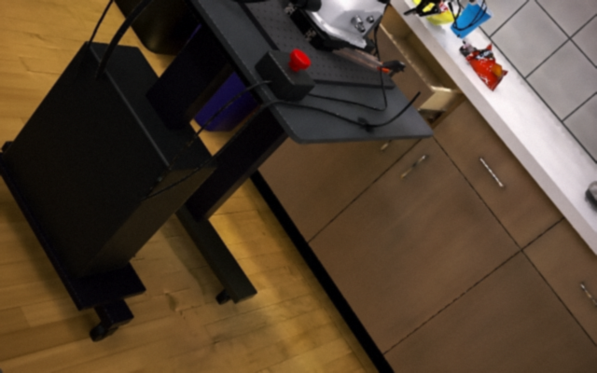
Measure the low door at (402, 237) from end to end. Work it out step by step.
True size ≈ 43.0 cm
Edge pixels: (366, 190), (452, 302)
Size in the image = √((452 - 366)² + (302 - 190)²) = 141 px
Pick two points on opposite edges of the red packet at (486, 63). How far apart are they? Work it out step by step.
True size ≈ 11.9 cm
Edge pixels: (477, 49), (500, 82)
Size in the image = √((500 - 477)² + (82 - 49)²) = 40 px
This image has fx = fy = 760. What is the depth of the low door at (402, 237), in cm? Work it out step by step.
Distance from the camera = focal length · true size / size in the image = 760 · 43.0 / 141 = 231.8 cm
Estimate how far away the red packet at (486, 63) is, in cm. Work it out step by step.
Distance from the camera = focal length · true size / size in the image = 760 · 11.9 / 40 = 226.1 cm
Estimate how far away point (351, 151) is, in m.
2.397
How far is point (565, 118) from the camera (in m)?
2.610
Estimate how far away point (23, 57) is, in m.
2.300
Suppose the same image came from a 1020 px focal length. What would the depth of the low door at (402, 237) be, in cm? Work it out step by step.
Distance from the camera = focal length · true size / size in the image = 1020 · 43.0 / 141 = 311.1 cm
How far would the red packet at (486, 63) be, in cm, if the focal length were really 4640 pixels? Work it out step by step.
Distance from the camera = focal length · true size / size in the image = 4640 · 11.9 / 40 = 1380.4 cm
